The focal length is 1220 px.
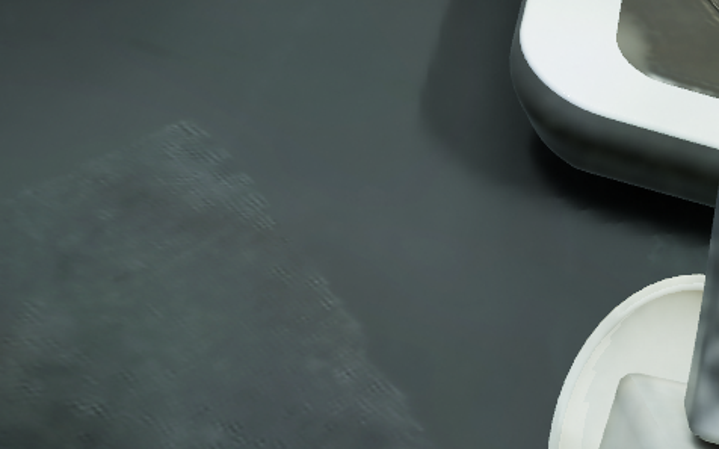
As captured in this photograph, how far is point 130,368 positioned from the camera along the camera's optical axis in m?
0.227

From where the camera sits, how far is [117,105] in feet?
0.888

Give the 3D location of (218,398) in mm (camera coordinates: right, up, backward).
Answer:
(-25, -31, -225)

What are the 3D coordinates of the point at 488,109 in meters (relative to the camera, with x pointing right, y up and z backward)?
(0.030, 0.027, -0.287)

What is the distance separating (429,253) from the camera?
10.04 inches

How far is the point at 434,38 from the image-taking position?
0.989 feet

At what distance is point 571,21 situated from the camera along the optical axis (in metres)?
0.260

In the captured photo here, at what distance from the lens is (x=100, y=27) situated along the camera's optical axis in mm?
286

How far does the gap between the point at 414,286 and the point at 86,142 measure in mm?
74

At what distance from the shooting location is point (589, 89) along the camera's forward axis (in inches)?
9.67

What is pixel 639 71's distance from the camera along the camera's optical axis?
0.826ft

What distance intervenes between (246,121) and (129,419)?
3.12 inches

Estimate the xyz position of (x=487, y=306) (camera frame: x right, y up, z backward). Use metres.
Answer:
(0.026, -0.017, -0.247)

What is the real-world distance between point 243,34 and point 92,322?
0.291 ft

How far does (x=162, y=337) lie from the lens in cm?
23.2
